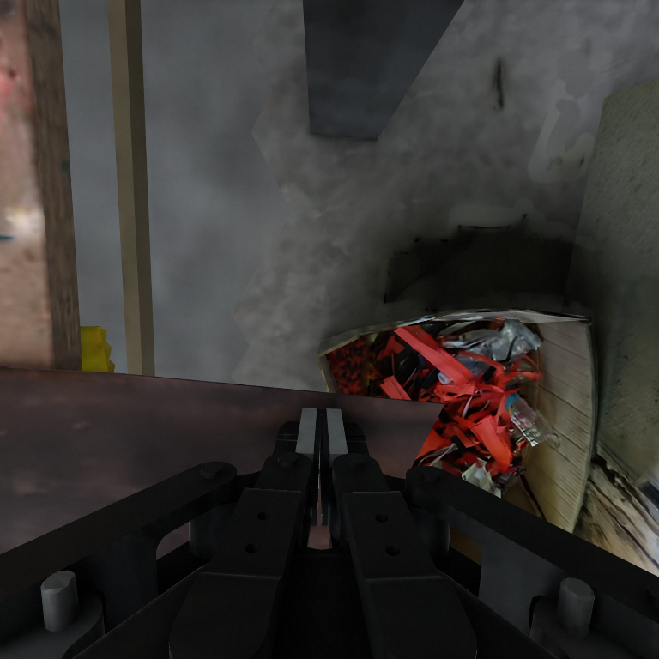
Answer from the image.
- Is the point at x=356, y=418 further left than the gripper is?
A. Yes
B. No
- B
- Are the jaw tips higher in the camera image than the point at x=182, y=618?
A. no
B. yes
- B
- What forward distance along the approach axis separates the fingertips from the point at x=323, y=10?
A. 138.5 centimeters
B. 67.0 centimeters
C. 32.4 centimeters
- C
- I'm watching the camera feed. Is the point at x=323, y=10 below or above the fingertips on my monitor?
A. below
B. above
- B
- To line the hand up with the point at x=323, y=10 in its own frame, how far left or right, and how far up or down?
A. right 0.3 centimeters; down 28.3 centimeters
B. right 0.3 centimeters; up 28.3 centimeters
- B
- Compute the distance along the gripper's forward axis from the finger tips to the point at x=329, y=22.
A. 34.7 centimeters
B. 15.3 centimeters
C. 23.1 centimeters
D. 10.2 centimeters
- A
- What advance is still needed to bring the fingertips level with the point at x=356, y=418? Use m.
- 0.008 meters
